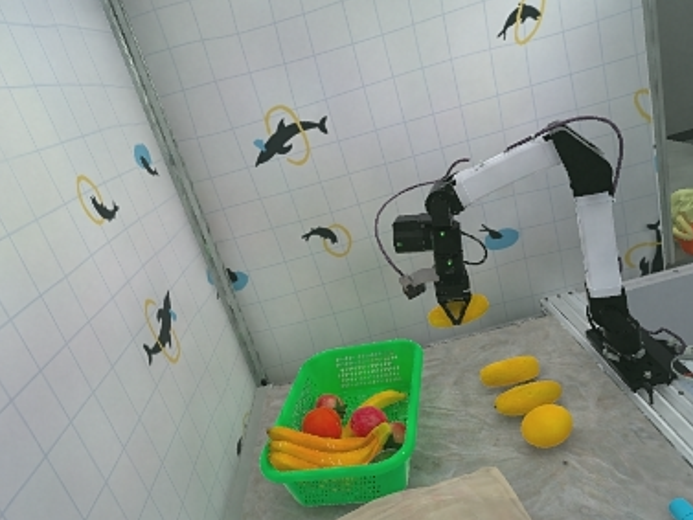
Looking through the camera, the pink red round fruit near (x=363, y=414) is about 38in away.
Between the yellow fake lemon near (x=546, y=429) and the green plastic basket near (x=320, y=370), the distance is 19in.
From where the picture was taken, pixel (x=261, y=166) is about 47in away.
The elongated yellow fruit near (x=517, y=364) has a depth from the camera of 40in.
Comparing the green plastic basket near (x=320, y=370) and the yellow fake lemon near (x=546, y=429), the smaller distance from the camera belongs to the yellow fake lemon.
